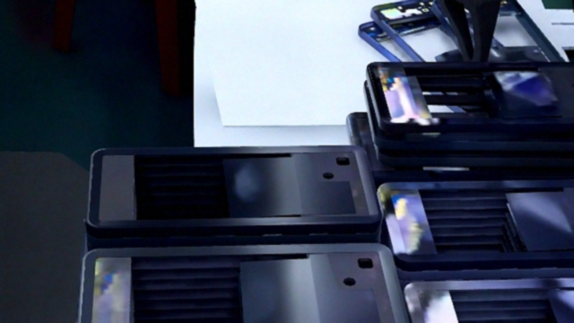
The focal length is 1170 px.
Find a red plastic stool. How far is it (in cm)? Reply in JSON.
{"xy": [175, 53], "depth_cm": 222.3}
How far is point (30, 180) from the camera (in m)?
1.594
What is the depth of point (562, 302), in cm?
65.1
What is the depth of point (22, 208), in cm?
154.4
